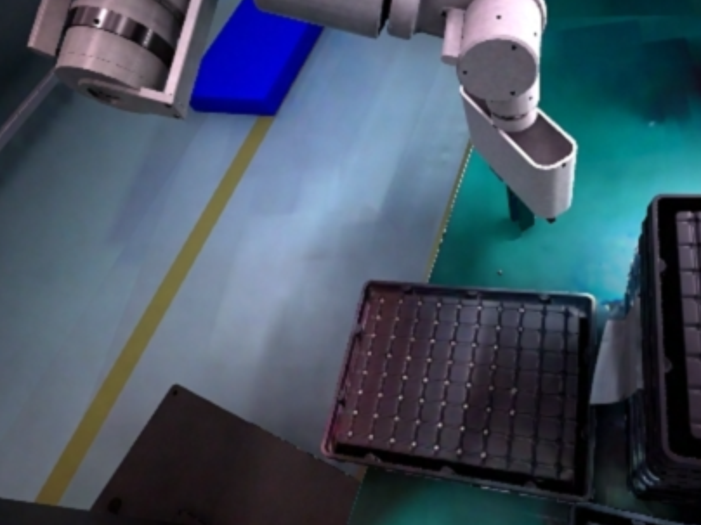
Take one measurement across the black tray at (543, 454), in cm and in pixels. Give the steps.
Physical span ≈ 22.4 cm
Edges: (456, 483), (471, 285)
Span in the image = √((471 - 456)² + (483 - 285)²) = 199 px
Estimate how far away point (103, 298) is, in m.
1.773
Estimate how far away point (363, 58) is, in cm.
210.9
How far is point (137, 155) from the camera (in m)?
2.133
